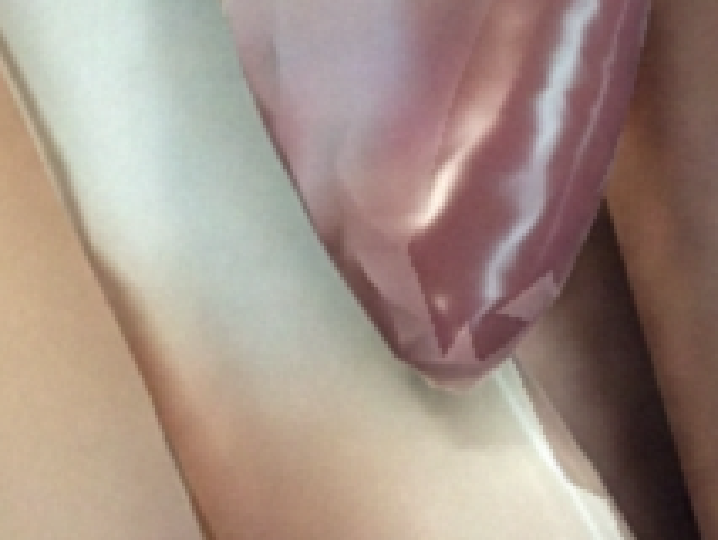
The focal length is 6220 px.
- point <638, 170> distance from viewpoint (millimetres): 737
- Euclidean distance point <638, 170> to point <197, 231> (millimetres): 75
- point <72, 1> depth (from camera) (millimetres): 688
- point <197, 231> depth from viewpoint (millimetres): 683
